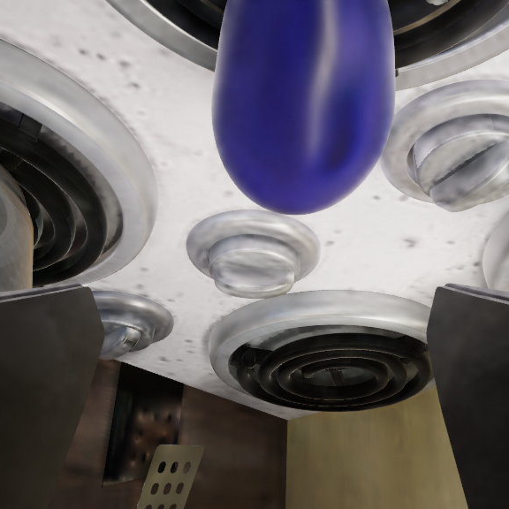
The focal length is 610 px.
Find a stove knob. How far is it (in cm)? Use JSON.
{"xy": [458, 160], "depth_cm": 18.5}
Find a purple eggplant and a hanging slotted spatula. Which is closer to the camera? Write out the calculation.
Purple eggplant: at (282, 116), depth ≈ 11.1 cm
Hanging slotted spatula: at (179, 499), depth ≈ 28.5 cm
Compare the depths: 11.1 < 28.5
Answer: purple eggplant
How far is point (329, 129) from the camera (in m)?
0.113
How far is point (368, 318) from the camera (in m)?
0.276
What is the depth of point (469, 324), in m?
0.075
